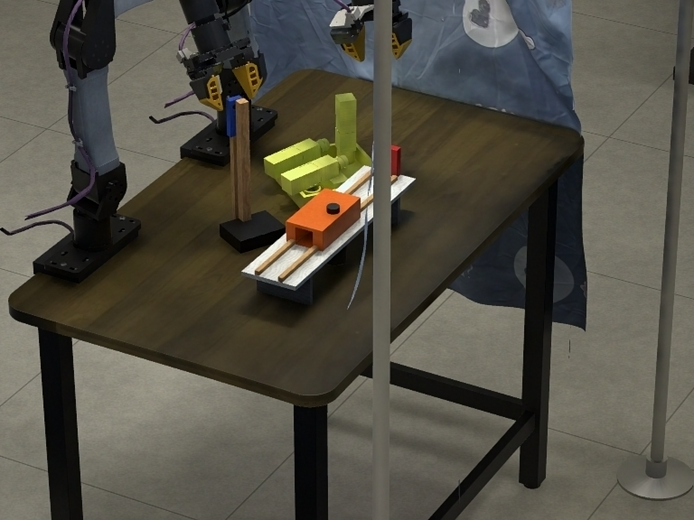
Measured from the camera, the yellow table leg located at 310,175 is 4.68 m away.
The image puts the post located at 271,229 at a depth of 4.58 m.
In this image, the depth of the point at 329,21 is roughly 5.11 m.
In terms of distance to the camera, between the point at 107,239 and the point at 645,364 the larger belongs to the point at 645,364.
